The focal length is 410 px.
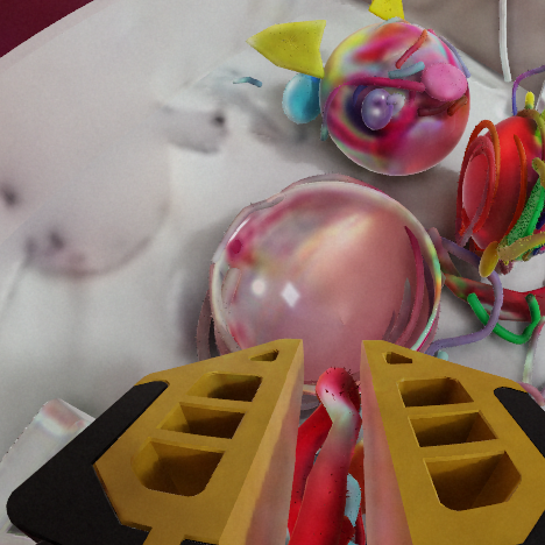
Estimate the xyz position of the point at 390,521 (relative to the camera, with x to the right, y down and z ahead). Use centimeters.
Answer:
(1.4, 3.4, 4.6)

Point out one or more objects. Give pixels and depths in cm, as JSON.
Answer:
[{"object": "long purple pipe cleaner", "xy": [465, 338], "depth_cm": 20.3}]

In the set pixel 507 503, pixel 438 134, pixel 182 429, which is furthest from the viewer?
pixel 438 134

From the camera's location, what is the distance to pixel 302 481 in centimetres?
8.9

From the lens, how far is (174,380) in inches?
2.77

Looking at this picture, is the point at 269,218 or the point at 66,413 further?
the point at 269,218

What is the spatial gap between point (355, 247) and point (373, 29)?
12.9 centimetres

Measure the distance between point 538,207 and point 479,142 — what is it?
7.2cm

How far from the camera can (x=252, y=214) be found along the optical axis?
0.194 m

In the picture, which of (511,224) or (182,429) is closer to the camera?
(182,429)

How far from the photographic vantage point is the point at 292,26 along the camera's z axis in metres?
0.222

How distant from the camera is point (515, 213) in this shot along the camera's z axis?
169 mm

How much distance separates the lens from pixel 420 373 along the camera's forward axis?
69mm

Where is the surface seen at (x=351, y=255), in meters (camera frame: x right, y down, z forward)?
(0.042, -0.009, 0.214)

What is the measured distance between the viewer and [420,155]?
8.64 inches

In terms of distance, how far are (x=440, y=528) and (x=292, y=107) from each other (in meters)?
0.237

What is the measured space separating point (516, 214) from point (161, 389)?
175 millimetres

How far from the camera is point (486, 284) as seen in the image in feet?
0.705
